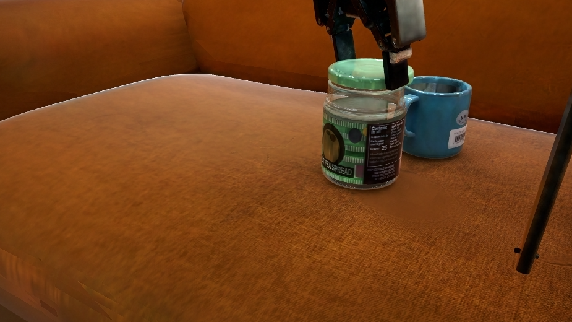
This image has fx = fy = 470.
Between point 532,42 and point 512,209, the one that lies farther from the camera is point 532,42.
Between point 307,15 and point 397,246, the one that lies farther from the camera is point 307,15.
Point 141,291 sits 42 centimetres from the camera.
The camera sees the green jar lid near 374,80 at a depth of 43 centimetres.
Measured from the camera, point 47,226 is 51 centimetres away.
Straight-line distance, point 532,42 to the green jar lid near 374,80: 37 centimetres.
